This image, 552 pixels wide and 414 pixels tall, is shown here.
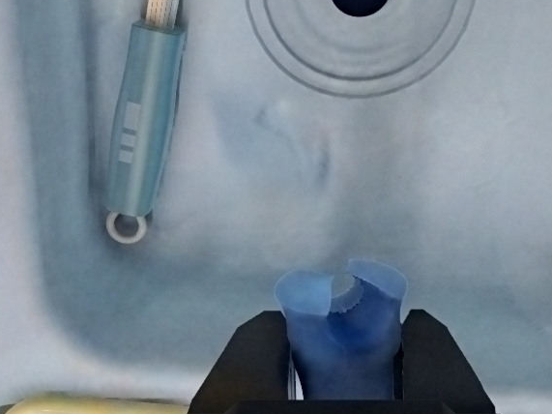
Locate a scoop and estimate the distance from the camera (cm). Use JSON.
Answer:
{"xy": [367, 320], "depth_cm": 15.2}

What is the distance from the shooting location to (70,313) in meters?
0.234

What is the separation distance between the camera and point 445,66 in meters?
0.249

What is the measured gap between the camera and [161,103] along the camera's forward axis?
0.799ft

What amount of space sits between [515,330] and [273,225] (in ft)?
0.280

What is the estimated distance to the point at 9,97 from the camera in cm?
20.4

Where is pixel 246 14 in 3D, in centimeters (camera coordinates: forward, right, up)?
(24.9, -0.9, 5.8)

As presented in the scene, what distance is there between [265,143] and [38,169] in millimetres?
75

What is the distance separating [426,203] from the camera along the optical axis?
0.265 meters

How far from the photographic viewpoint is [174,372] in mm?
230

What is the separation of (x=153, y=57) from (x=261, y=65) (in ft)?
0.113

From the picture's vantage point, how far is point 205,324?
24.9 centimetres

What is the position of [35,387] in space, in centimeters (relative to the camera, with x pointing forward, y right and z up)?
(23.2, -6.6, -5.0)

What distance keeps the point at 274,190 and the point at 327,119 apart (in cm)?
3.0

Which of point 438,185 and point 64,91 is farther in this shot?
point 438,185

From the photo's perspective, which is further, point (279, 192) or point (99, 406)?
point (279, 192)

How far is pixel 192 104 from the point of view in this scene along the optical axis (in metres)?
0.260

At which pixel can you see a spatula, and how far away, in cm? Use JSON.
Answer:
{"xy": [139, 182], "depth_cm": 25.2}
